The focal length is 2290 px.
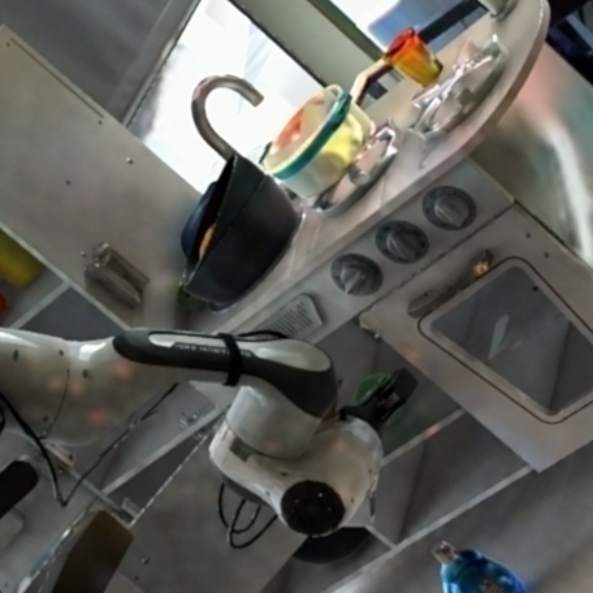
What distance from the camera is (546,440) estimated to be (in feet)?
8.647

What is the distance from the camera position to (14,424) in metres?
2.383

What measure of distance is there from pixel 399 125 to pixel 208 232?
25.6 centimetres

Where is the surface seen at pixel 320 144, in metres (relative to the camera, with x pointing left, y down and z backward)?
(-0.027, -0.168, -2.543)

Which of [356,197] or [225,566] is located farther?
[225,566]

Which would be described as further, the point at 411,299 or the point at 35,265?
the point at 35,265

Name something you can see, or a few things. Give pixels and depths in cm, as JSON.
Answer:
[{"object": "black pan", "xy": [221, 215], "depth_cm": 261.1}, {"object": "black bowl", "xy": [256, 250], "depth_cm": 262.4}]

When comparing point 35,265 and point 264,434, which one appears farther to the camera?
point 35,265

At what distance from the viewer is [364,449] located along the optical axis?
2565 millimetres

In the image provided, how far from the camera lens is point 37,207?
8.821 ft

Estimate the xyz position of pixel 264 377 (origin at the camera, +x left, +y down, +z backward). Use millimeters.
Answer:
(34, 87, -2457)

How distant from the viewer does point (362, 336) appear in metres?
2.985

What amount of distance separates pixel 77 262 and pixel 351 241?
362 mm

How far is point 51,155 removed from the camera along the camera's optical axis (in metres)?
2.751

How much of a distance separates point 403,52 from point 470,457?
20.89 inches

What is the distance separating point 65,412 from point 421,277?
0.429 metres

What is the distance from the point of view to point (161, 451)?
2.814 meters

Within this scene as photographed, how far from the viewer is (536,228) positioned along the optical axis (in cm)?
244.7
